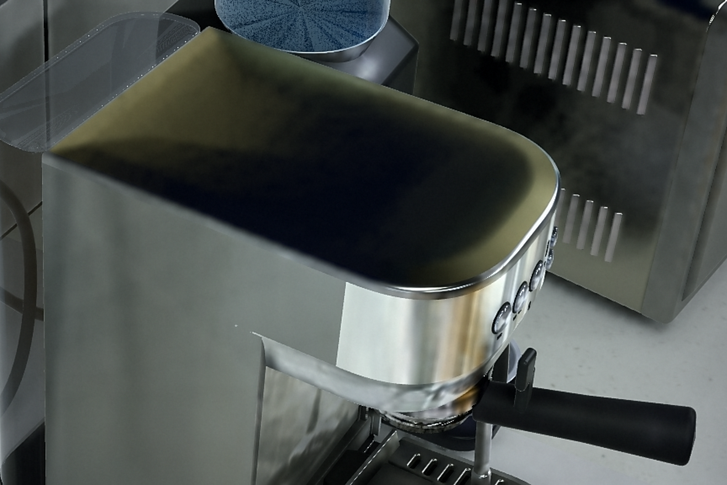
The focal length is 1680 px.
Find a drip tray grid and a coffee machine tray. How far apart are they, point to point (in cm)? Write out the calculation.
Drip tray grid: at (411, 455), depth ~ 107.4 cm
Coffee machine tray: at (386, 452), depth ~ 106.7 cm
Gap in the image plane ~ 1.6 cm
Depth gap = 107.4 - 106.7 = 0.7 cm
Straight-line distance = sqrt(gap in the image plane**2 + depth gap**2) = sqrt(1.6**2 + 0.7**2) = 1.7 cm
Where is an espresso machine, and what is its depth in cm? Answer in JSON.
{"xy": [155, 228], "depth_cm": 85.8}
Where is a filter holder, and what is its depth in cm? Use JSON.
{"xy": [558, 418], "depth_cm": 88.7}
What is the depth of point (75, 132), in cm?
88.7
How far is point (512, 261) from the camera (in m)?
0.827
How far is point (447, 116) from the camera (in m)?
0.919
